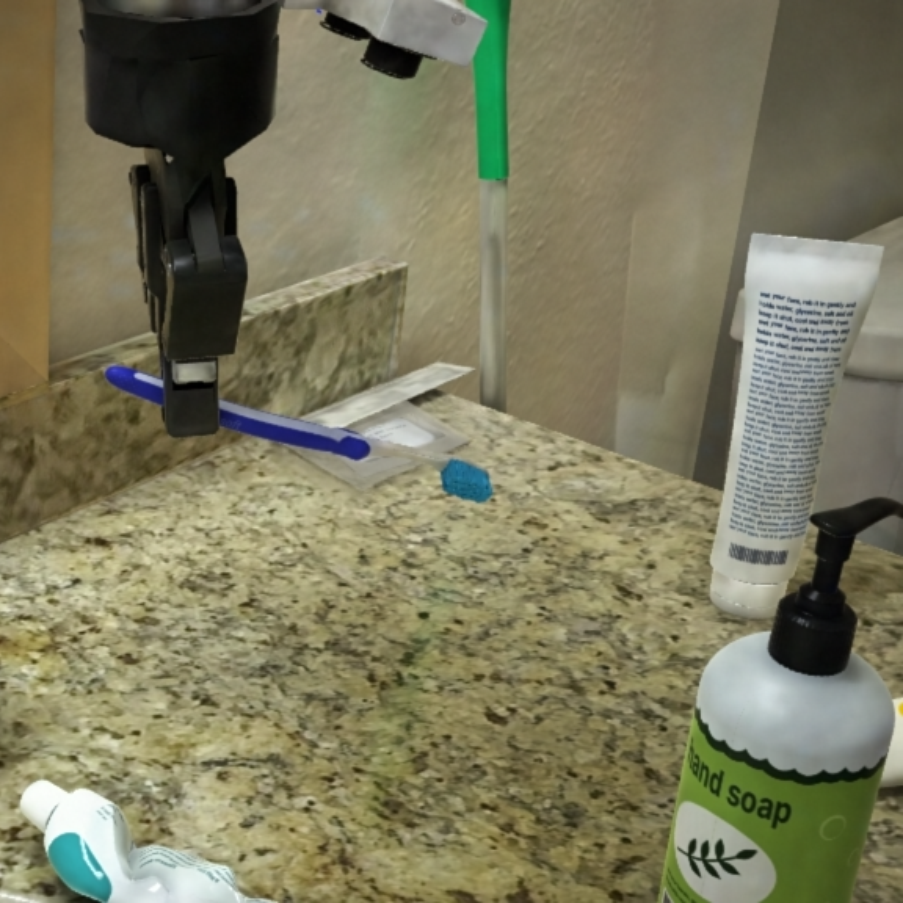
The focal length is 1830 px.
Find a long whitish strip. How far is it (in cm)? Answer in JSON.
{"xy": [411, 389], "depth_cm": 113.8}
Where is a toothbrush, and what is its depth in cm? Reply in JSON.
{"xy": [325, 439], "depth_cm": 76.2}
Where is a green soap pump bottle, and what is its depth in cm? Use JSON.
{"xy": [756, 743], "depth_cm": 61.0}
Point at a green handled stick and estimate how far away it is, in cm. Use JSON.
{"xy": [497, 10], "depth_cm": 107.1}
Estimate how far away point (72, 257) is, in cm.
93.4
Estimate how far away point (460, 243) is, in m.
1.23
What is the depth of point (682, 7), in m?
1.37
